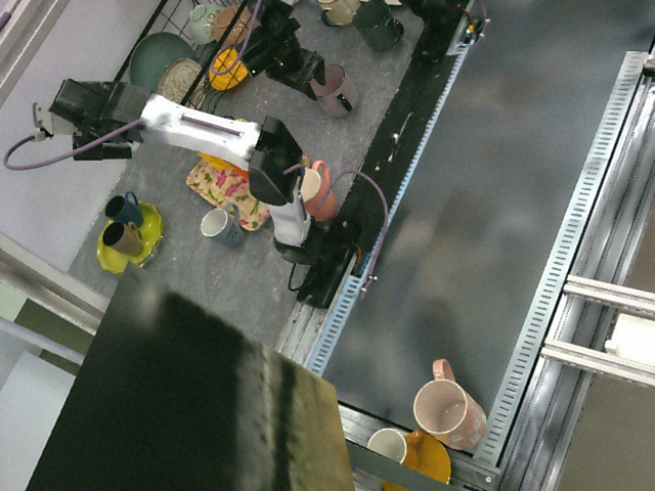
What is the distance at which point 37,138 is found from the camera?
1.217 metres

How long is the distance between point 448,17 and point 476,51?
0.330ft

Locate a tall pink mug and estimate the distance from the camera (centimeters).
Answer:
(465, 418), 112.8 centimeters

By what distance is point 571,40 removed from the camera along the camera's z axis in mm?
1500

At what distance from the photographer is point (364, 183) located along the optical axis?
1579mm

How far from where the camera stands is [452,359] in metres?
1.304

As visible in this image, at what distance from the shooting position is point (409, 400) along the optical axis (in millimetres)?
1306

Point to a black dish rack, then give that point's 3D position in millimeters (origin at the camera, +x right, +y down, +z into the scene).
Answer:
(189, 94), at (-327, -359, 1750)

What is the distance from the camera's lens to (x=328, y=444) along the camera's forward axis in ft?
2.477

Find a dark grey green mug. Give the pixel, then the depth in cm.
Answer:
(373, 31), 166.6 cm

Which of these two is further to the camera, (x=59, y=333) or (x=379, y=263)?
(x=59, y=333)

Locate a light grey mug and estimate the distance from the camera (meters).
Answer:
[222, 234], 1.595 meters

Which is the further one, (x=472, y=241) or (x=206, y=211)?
(x=206, y=211)

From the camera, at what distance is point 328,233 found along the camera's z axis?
153.1cm

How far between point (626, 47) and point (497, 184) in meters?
0.368

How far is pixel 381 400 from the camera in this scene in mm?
1331

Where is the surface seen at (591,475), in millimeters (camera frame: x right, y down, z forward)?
(657, 573, 1836)

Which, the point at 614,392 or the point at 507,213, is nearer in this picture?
the point at 507,213

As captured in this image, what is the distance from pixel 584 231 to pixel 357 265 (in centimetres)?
44.0

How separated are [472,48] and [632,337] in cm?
73.7

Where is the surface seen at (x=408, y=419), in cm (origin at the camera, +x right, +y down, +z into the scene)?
(14.3, 30.6, 129.0)
